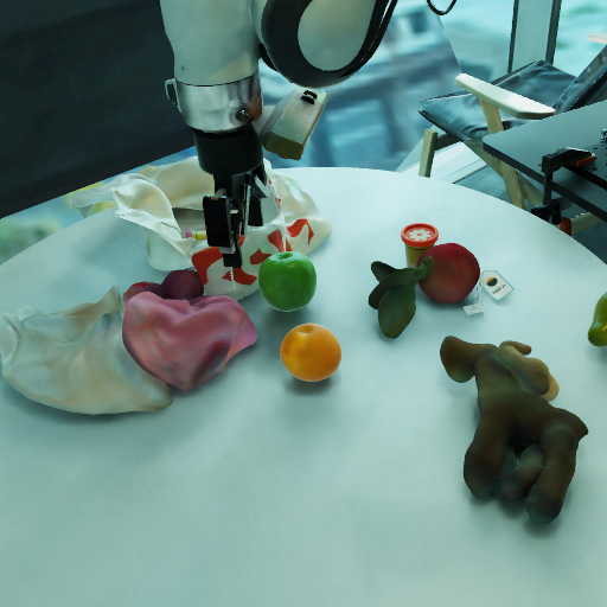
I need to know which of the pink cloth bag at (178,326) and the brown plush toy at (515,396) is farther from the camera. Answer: The pink cloth bag
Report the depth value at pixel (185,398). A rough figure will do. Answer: 76 centimeters
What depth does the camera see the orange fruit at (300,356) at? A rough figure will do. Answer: 71 centimeters
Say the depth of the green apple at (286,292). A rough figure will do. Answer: 81 centimeters
